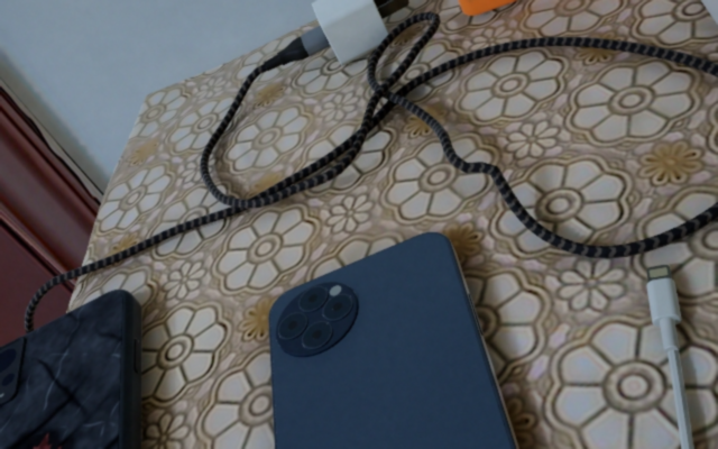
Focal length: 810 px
Tell me how far into the scene the black braided cable seen at [284, 185] sits, measured from the camera. Report lengths in millimeters. Return JSON. Answer: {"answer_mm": 356}
Could you estimate how far the white cable plug seen at [668, 296] is from the camera in millimeters? Return JSON. Answer: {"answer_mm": 231}
Tell me if the point at [33, 97] is beyond 830 mm from the camera. Return JSON. Answer: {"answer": false}
how far away is the point at [11, 359] from the camera in this shot
Report lengths in millimeters. Return JSON. Answer: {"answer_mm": 338}
